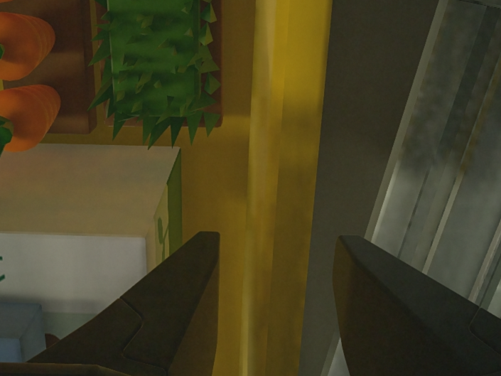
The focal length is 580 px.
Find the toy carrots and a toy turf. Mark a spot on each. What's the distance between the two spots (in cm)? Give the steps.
Toy carrots: at (56, 27), depth ≈ 14.1 cm
Toy turf: at (150, 67), depth ≈ 12.9 cm
Offset across the image ≈ 2.7 cm
Depth offset = 14.1 - 12.9 = 1.2 cm
Distance = √(offset across the image² + depth offset²) = √(2.7² + 1.2²) = 3.0 cm
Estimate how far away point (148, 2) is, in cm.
12.4
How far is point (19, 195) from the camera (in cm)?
12.5
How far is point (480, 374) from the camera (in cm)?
6.0
